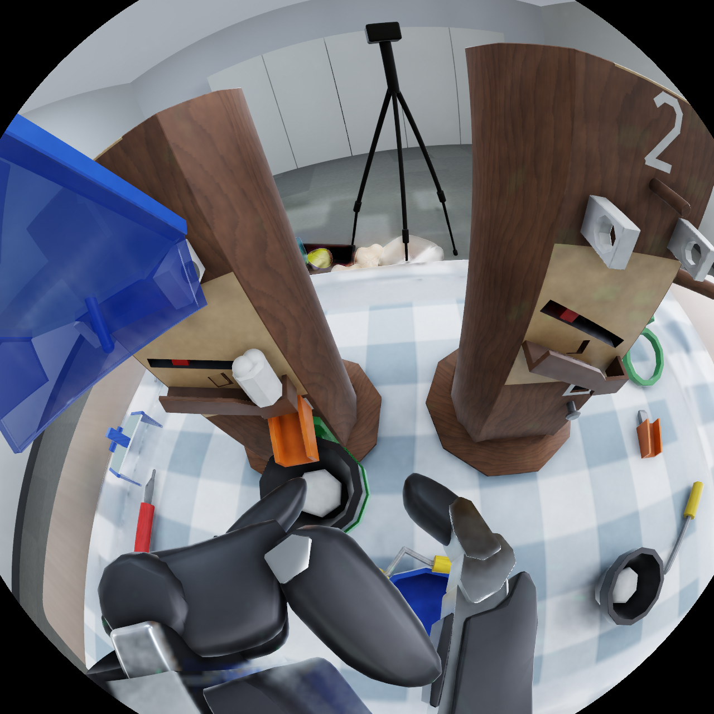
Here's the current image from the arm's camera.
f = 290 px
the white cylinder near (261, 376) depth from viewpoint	12 centimeters
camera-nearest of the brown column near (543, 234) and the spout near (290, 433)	the brown column
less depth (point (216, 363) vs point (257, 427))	point (216, 363)
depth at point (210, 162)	7 centimeters
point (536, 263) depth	8 centimeters
